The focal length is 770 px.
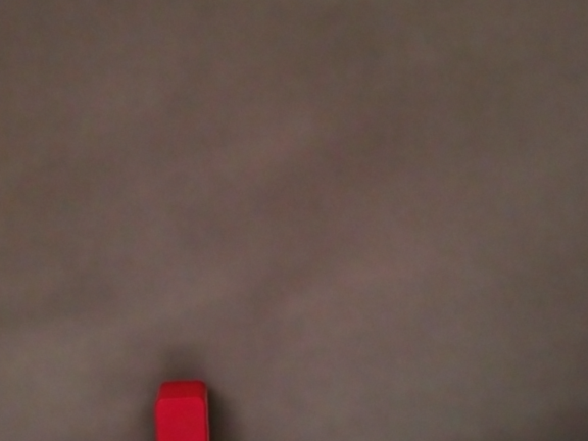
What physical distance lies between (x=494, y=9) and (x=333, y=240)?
0.215ft

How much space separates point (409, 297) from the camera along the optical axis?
0.622ft

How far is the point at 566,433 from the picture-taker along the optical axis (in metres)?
0.197

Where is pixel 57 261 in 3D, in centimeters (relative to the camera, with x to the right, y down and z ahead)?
(-5.6, 1.0, 18.1)

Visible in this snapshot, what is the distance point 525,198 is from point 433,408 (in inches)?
2.22

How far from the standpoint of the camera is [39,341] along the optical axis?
0.598ft

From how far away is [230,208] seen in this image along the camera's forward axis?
0.183m

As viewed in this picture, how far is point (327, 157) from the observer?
0.184 meters

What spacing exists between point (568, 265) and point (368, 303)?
0.050 metres

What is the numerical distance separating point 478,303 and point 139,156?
8.9cm

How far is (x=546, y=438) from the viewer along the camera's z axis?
0.197 meters

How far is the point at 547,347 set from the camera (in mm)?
194

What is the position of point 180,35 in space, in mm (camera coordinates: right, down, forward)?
(-26, -43, 178)

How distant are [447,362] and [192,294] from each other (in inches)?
2.56

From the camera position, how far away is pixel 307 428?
19.1 cm

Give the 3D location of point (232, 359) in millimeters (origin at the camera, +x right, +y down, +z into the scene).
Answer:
(-15, 34, 187)

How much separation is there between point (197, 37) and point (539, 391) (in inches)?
4.73

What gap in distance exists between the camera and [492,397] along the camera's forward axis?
19.4 cm
